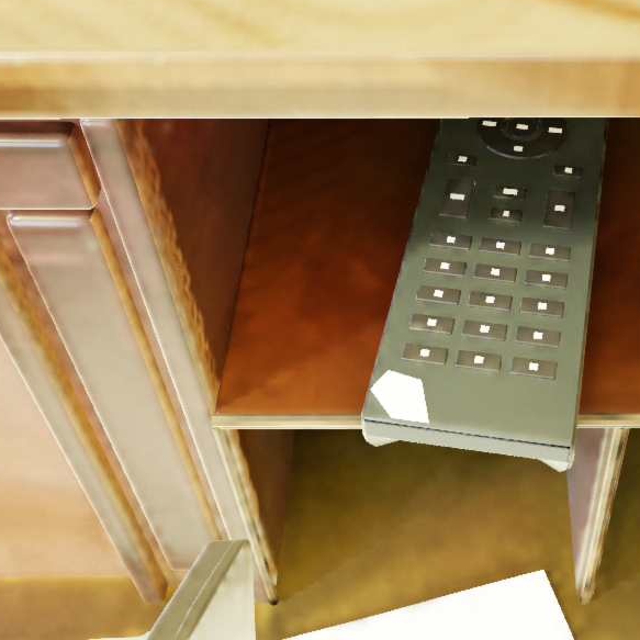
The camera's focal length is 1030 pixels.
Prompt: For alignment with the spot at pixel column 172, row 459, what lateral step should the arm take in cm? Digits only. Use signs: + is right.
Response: -8.5

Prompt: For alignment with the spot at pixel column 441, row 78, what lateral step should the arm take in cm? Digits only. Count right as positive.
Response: -0.7

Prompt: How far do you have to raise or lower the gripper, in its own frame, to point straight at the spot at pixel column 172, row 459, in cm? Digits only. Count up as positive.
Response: -1.7

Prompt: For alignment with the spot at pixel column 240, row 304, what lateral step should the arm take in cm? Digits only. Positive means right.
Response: -6.7

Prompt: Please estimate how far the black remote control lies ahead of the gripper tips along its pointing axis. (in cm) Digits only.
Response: 11.8

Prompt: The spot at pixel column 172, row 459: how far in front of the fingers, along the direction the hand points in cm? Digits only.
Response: 12.5

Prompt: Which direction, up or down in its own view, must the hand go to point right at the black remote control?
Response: up

